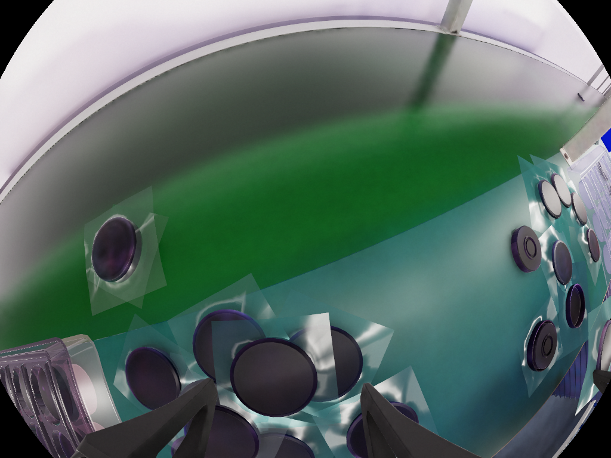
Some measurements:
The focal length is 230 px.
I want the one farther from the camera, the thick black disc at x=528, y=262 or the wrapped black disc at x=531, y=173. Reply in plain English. Given the thick black disc at x=528, y=262 and the wrapped black disc at x=531, y=173, the farther one from the lens is the wrapped black disc.
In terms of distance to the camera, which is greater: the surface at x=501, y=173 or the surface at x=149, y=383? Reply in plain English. Of the surface at x=501, y=173 and the surface at x=149, y=383, the one sitting further away is the surface at x=501, y=173.
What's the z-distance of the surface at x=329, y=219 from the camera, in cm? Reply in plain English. From the lens, the surface at x=329, y=219 is about 20.5 cm away.
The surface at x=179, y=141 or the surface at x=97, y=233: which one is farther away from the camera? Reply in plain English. Between the surface at x=179, y=141 and the surface at x=97, y=233, the one lying at greater depth is the surface at x=179, y=141.
